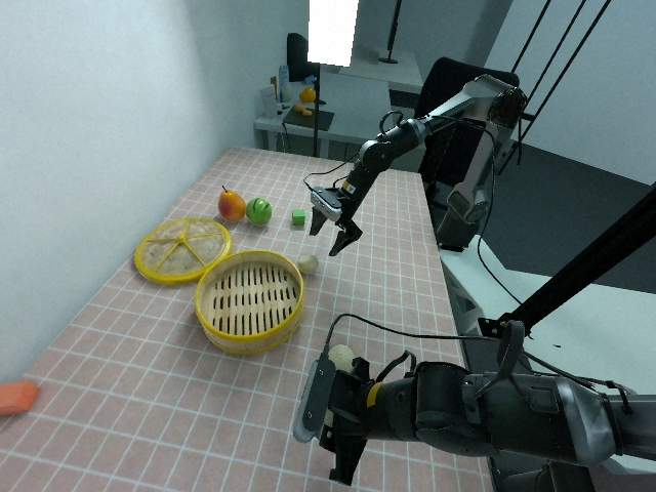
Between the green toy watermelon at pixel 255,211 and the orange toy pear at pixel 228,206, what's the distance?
79 mm.
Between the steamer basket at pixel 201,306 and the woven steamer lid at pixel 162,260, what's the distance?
169 mm.
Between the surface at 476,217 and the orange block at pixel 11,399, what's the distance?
982 mm.
